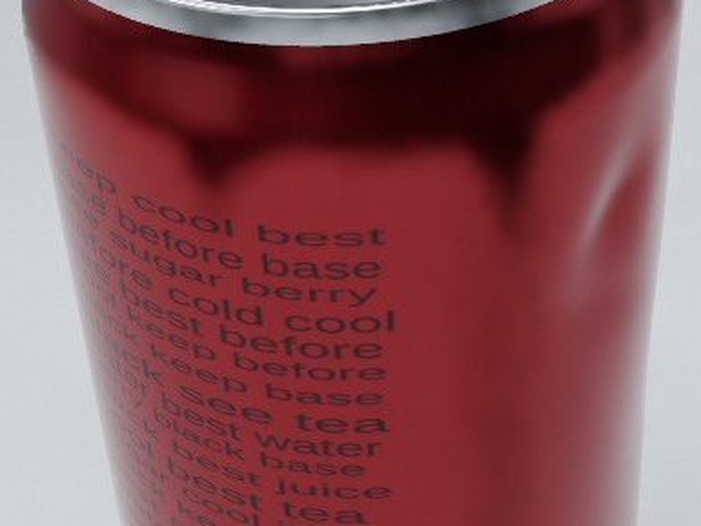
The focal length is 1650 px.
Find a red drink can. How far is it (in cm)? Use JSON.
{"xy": [368, 42], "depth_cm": 11.6}
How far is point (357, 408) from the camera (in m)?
0.14
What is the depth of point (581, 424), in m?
0.15
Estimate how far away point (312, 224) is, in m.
0.12
